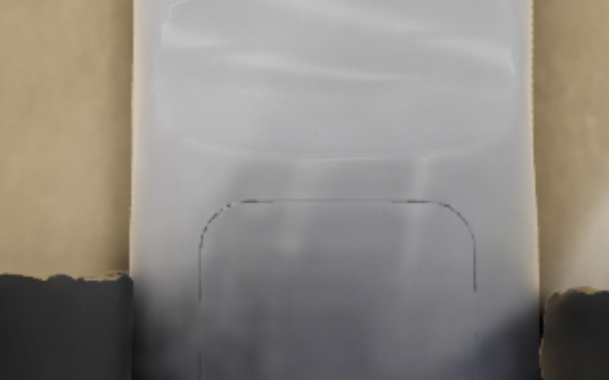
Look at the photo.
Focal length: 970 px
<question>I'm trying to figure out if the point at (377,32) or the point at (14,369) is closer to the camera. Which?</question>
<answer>point at (14,369)</answer>
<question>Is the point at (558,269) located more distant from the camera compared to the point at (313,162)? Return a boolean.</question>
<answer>True</answer>
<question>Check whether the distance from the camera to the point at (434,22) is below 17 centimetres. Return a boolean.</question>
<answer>True</answer>
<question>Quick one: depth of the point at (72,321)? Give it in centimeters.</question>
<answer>8</answer>
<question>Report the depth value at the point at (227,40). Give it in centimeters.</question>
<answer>10</answer>
